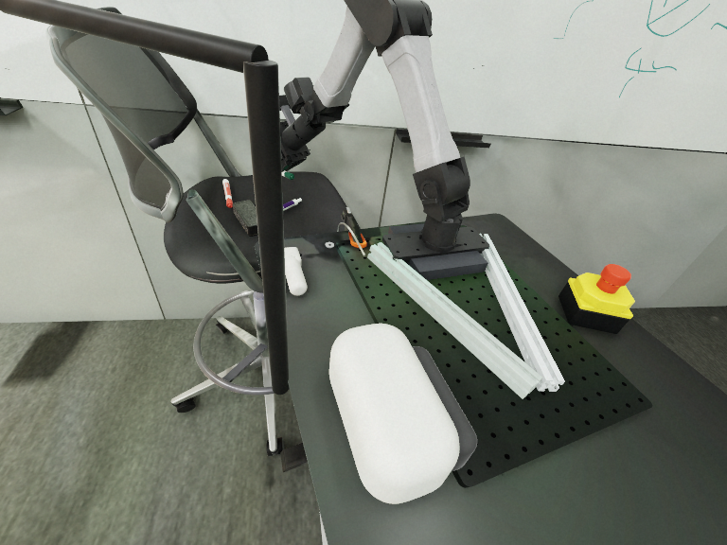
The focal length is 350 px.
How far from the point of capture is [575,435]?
1.373 feet

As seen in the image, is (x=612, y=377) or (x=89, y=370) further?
(x=89, y=370)

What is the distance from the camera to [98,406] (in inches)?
48.97

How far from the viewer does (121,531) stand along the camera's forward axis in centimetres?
98.9

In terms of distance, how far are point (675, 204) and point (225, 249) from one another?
74.45 inches

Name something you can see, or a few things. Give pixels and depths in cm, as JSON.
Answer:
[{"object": "white handheld gadget", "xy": [291, 263], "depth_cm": 57.7}, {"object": "black chair", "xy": [206, 239], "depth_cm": 83.9}, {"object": "stop button", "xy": [606, 307], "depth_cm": 54.4}, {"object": "marker tray", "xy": [466, 141], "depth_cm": 113.5}]

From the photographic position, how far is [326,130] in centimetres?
112.8

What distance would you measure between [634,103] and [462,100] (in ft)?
2.08

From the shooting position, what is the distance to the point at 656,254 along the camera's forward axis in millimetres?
1749

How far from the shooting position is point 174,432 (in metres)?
1.21

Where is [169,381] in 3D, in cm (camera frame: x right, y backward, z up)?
(-74.7, -134.6, -42.2)

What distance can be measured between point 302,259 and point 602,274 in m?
0.49

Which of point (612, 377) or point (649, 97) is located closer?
point (612, 377)

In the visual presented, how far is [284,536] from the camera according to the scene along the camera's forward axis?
1023mm

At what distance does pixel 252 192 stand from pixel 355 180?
39.6cm

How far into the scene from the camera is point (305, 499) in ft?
3.62

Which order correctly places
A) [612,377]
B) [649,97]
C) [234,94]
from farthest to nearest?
[649,97] > [234,94] > [612,377]

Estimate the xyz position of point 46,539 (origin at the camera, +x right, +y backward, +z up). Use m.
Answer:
(-0.868, -0.956, -0.733)
